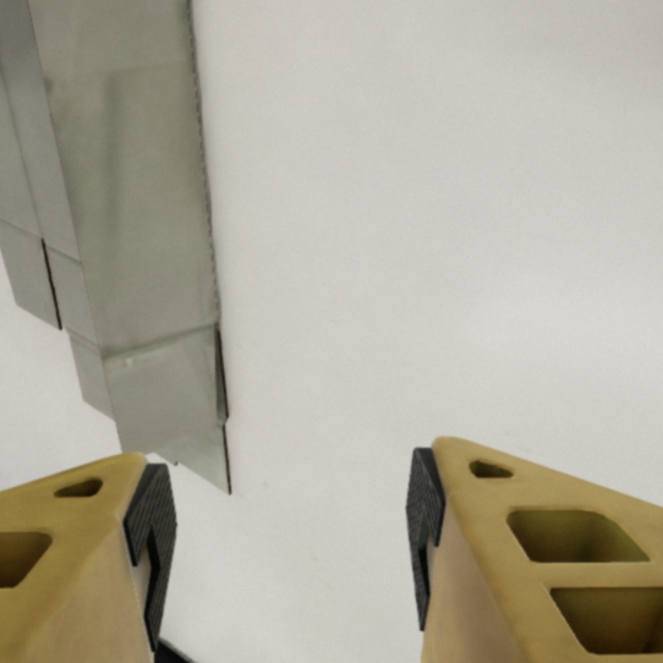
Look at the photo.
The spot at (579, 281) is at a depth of 153 mm.
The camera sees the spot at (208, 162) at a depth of 210 mm.
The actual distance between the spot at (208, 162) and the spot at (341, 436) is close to 94 mm.
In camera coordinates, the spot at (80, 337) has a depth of 310 mm.
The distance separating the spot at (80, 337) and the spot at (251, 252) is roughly 128 mm.
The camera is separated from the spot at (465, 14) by 140 mm.
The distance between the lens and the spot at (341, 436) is 231 mm.
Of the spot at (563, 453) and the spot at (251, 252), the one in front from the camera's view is the spot at (563, 453).
